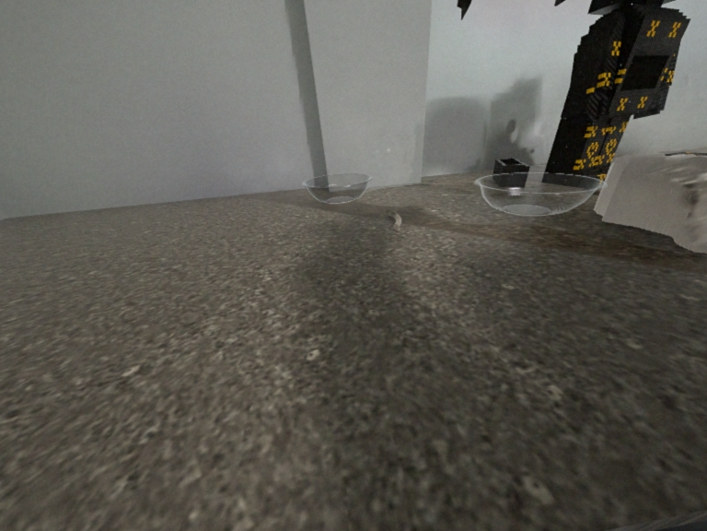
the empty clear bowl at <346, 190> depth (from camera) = 50.7 cm.
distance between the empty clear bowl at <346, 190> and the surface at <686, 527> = 86.4 cm.
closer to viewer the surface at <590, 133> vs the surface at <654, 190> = The surface at <654, 190>.
